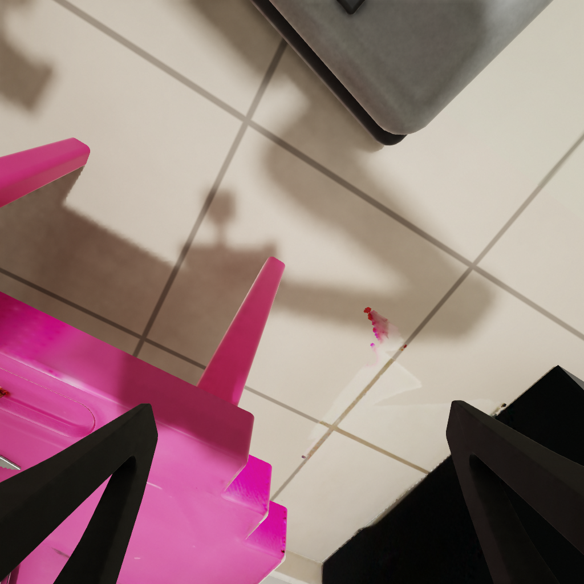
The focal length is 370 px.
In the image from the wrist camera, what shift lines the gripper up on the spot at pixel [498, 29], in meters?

0.195 m to the right, then 0.168 m up

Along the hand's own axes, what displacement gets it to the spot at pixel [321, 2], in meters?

0.021 m to the right, then 0.190 m up, then 0.349 m forward

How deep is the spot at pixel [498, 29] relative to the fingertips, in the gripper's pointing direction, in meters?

0.347 m

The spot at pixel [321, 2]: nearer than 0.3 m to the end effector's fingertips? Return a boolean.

False

